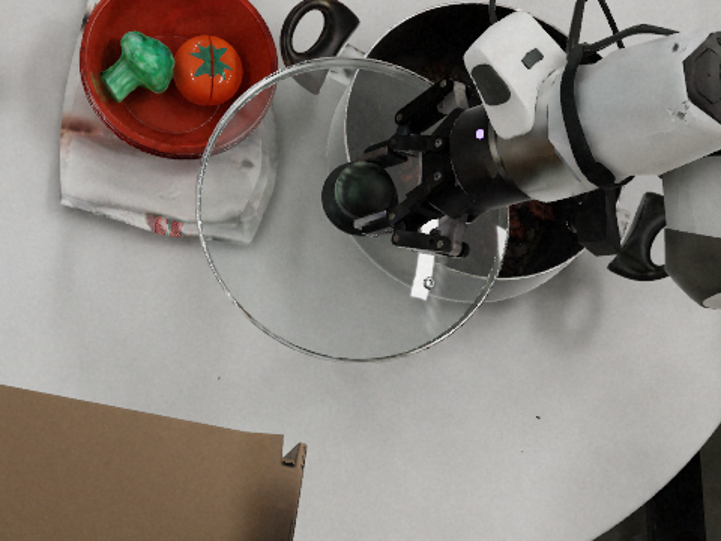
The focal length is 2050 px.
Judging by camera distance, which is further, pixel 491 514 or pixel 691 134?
pixel 491 514

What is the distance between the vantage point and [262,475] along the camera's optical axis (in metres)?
0.940

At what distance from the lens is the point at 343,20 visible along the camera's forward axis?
5.501ft

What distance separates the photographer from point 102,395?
1650mm

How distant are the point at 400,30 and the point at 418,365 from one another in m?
0.281

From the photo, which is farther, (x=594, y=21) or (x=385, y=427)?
(x=594, y=21)

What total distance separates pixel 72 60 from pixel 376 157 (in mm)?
327

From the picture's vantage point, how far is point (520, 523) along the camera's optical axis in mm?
1700

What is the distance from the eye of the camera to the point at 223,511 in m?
0.931

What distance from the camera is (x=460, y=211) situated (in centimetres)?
145.6

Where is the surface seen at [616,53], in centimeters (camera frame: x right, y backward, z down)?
(16.9, -134.6, -14.3)

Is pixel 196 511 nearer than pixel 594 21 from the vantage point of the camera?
Yes

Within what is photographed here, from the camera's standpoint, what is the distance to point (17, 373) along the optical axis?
163.9 cm

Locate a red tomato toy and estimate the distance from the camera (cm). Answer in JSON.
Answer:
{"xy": [191, 72], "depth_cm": 168.4}

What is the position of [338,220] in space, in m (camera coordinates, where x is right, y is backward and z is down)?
(-0.016, -1.546, -0.038)

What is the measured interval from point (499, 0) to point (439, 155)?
1.301 feet

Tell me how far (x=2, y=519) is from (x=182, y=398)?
758 millimetres

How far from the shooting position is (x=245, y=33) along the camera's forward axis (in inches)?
67.64
